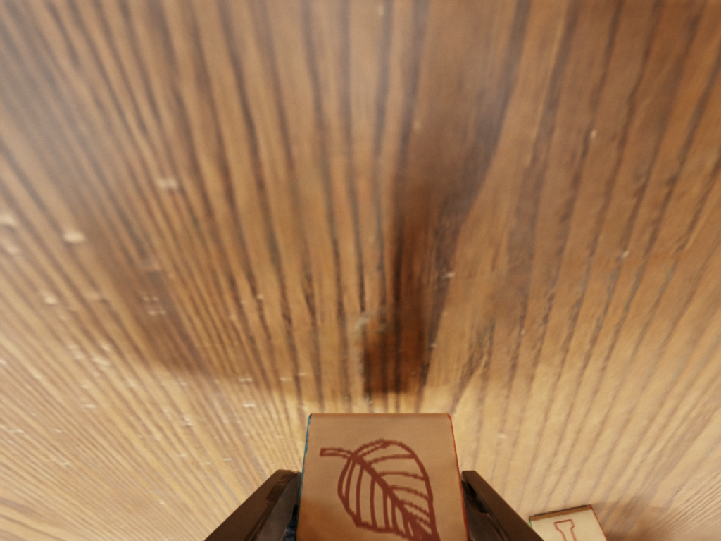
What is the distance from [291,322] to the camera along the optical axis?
0.094 m

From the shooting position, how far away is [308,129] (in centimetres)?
6.4

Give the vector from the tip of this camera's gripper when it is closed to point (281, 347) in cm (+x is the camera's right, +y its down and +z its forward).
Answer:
(-2.4, -3.1, 1.0)

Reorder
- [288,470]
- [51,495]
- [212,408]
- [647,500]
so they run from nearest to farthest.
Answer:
[288,470], [212,408], [51,495], [647,500]

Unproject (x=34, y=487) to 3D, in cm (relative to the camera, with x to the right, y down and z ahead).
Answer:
(-11.4, 7.6, 13.9)

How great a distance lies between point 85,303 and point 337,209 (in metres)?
0.058

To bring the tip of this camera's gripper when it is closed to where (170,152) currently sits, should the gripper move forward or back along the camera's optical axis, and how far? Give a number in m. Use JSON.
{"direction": "back", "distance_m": 0.025}

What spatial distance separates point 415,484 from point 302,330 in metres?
0.041

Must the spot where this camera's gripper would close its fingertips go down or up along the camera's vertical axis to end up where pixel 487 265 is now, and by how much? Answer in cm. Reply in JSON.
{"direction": "up", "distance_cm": 5.1}

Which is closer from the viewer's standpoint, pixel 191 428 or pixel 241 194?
pixel 241 194

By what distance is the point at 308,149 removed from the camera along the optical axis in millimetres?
66

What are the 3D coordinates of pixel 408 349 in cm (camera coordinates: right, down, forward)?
(1.3, 2.0, 10.4)

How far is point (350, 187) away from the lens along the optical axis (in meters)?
0.072

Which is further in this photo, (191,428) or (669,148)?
(191,428)

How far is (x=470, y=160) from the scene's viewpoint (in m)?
0.070

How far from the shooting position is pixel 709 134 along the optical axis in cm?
7.0

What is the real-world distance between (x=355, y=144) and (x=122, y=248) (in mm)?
49

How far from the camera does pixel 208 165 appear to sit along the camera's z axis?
67 millimetres

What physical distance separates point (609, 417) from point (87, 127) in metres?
0.165

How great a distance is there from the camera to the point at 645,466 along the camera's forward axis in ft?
0.553

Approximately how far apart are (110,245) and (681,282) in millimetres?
126

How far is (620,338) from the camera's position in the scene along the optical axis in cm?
10.8

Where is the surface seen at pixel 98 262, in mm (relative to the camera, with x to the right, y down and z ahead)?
(-51, -2, 78)

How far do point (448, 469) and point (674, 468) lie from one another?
160 millimetres

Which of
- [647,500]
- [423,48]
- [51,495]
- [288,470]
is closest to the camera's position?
[423,48]

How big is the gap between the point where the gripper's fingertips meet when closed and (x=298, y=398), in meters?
0.036

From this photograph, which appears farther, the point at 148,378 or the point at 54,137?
the point at 148,378
